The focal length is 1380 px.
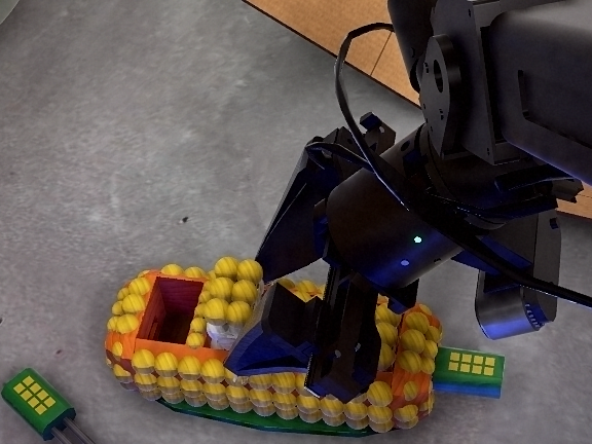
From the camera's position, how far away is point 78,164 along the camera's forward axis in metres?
0.86

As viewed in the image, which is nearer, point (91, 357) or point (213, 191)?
point (91, 357)

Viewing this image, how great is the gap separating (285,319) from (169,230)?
0.22m

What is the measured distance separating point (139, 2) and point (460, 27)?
1.573ft

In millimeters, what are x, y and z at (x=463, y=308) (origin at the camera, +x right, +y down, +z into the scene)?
(93, 48, 766)

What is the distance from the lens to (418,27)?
60.2 cm

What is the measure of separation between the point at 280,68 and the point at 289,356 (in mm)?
292

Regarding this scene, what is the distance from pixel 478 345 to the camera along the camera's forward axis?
29.53 inches

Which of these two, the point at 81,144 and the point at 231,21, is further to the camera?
the point at 231,21

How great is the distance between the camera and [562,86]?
0.42m

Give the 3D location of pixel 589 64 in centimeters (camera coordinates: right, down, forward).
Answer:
(8.3, -4.5, 38.7)

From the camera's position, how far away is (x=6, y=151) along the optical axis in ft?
2.85

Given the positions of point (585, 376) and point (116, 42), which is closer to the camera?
point (585, 376)

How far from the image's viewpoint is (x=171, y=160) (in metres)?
0.85

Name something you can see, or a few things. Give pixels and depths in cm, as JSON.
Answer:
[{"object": "green block", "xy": [59, 416], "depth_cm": 72.3}]

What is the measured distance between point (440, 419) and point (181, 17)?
0.36 metres

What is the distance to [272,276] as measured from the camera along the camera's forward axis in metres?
0.72

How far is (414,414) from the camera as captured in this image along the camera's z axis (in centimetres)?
69.2
